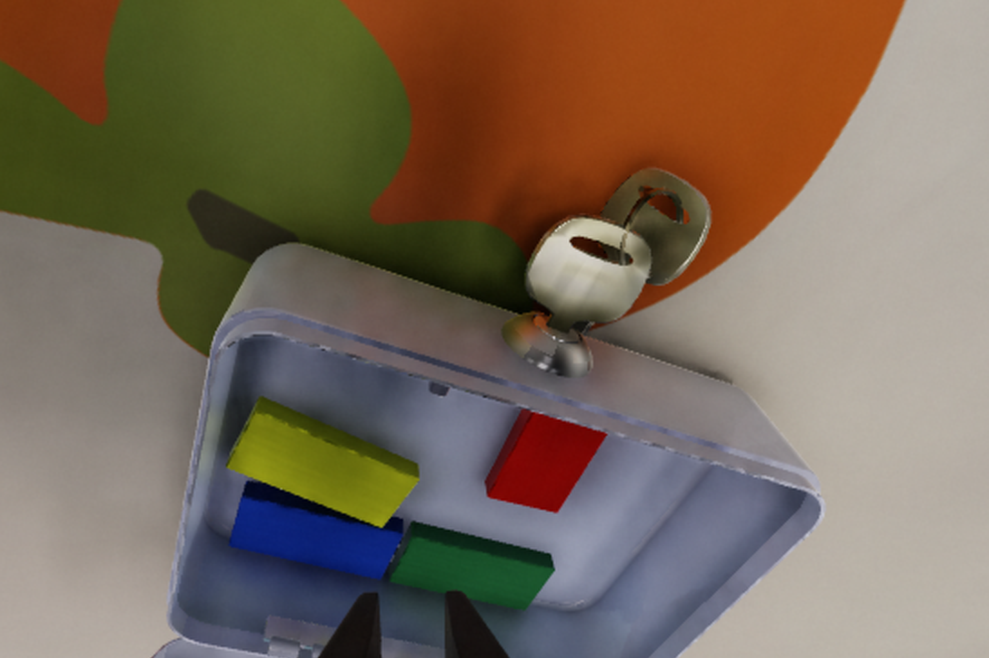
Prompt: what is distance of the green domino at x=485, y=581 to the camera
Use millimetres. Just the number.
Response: 176

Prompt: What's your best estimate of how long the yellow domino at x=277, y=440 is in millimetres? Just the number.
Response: 45

